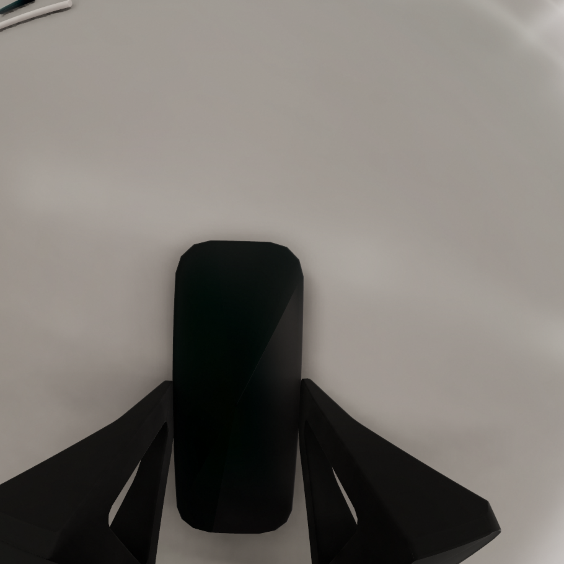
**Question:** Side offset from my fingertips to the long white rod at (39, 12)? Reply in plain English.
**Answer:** Best guess: 14.8 centimeters to the left.

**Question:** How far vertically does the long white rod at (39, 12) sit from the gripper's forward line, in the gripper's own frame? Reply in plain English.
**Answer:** Offset is 20.8 centimeters up.

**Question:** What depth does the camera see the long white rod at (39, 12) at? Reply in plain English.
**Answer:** Approximately 12.7 centimeters.

